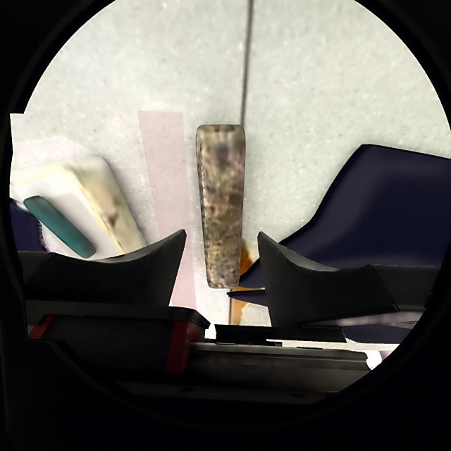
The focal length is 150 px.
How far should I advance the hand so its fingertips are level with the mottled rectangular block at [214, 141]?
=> Approx. 6.6 cm.
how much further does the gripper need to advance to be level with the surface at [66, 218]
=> 2.1 cm.
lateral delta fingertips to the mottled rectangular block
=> Around 0.9 cm to the left.
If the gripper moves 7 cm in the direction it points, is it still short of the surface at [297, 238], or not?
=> No
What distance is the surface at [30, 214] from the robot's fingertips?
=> 29.7 cm away.
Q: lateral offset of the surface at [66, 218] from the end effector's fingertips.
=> Approximately 18.4 cm to the left.
